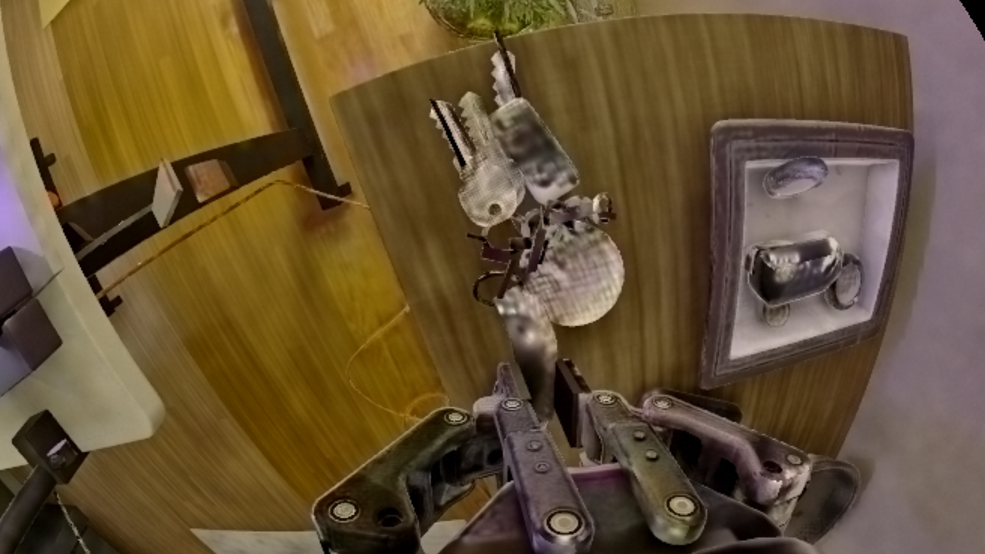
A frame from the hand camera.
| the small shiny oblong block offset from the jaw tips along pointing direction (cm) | 1.2 |
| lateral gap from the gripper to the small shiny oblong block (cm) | right 13.0 |
